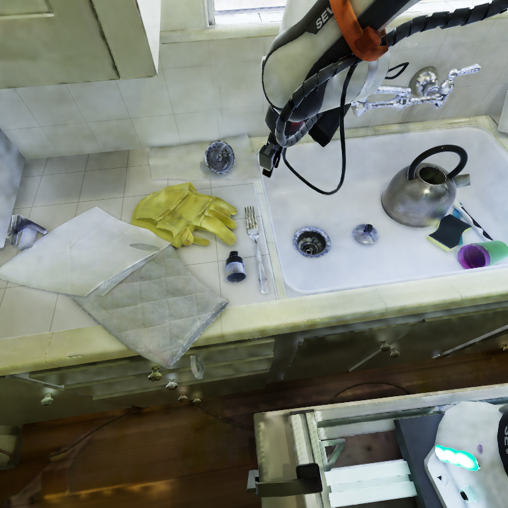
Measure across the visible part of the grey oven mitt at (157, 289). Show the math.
True size ≈ 18.4 cm
Edges: (115, 335), (183, 262)
Apparent size = √((183 − 115)² + (335 − 262)²) = 100 px
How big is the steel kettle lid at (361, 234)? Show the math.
True size ≈ 7.4 cm
Edges: (352, 234), (378, 234)
Apparent size = 378 − 352 = 26 px
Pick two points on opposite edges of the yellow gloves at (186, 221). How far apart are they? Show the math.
True size ≈ 13.7 cm
Edges: (174, 245), (201, 193)
Apparent size = √((201 − 174)² + (245 − 193)²) = 59 px
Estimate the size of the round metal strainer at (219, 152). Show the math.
True size ≈ 8.2 cm
Edges: (219, 140), (219, 173)
Apparent size = 173 − 140 = 33 px
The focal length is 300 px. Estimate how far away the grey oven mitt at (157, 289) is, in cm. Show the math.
Depth = focal length × true size ÷ apparent size = 300 × 18.4 ÷ 100 = 55.2 cm
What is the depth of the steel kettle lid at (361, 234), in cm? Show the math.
Depth = focal length × true size ÷ apparent size = 300 × 7.4 ÷ 26 = 85.4 cm
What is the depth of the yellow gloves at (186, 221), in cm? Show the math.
Depth = focal length × true size ÷ apparent size = 300 × 13.7 ÷ 59 = 69.7 cm
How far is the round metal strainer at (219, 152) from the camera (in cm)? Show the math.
Depth = focal length × true size ÷ apparent size = 300 × 8.2 ÷ 33 = 74.5 cm
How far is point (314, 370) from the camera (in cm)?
112.6
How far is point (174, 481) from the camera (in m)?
1.170
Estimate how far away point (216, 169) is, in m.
0.771
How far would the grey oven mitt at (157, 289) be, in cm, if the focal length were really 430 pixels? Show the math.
Depth = focal length × true size ÷ apparent size = 430 × 18.4 ÷ 100 = 79.1 cm
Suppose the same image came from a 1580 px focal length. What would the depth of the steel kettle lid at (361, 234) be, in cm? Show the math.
Depth = focal length × true size ÷ apparent size = 1580 × 7.4 ÷ 26 = 449.7 cm
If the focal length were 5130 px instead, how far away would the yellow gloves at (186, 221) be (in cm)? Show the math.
Depth = focal length × true size ÷ apparent size = 5130 × 13.7 ÷ 59 = 1191.2 cm
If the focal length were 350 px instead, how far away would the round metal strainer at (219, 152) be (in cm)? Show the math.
Depth = focal length × true size ÷ apparent size = 350 × 8.2 ÷ 33 = 87.0 cm
